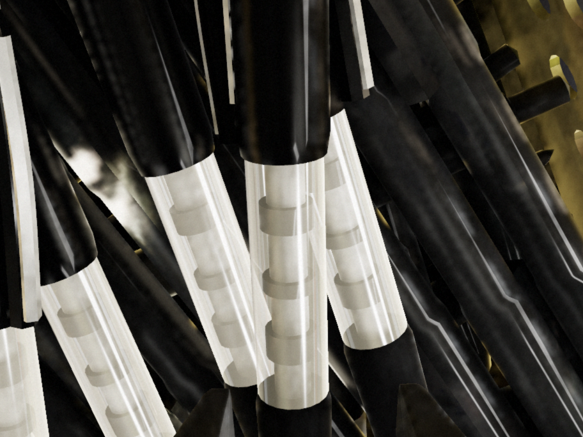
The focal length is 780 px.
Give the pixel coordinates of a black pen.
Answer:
(454,76)

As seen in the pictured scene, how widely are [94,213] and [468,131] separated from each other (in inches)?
2.29

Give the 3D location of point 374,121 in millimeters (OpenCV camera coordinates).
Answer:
(12, -14, 113)

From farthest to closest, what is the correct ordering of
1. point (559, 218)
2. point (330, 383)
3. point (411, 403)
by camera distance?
1. point (330, 383)
2. point (559, 218)
3. point (411, 403)

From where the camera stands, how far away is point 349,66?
4.00 inches

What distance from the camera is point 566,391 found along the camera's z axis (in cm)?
13.0

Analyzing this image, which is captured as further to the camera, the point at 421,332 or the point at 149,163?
the point at 421,332

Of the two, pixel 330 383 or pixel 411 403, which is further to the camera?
pixel 330 383

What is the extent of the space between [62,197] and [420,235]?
5.4 centimetres

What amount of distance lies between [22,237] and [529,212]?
7.3cm

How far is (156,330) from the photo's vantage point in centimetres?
12.6

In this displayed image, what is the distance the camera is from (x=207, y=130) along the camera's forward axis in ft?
0.348

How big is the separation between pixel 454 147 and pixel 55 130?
0.059 metres

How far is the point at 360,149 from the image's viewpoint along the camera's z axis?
0.117 meters

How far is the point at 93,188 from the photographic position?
0.386ft

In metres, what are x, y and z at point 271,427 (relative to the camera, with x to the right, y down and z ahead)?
(-0.003, 0.029, 0.109)

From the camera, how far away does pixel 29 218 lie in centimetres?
9.5

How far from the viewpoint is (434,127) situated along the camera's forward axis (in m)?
0.121
